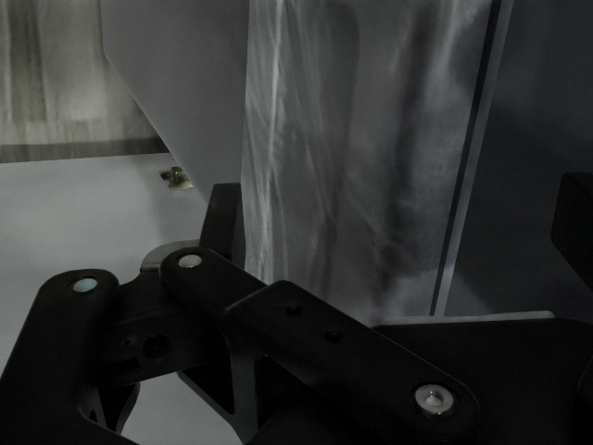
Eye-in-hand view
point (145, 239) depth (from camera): 59.7 cm
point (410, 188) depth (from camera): 16.0 cm
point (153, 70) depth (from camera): 48.1 cm
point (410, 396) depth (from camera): 7.6 cm
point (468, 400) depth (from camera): 7.4 cm
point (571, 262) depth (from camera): 15.3 cm
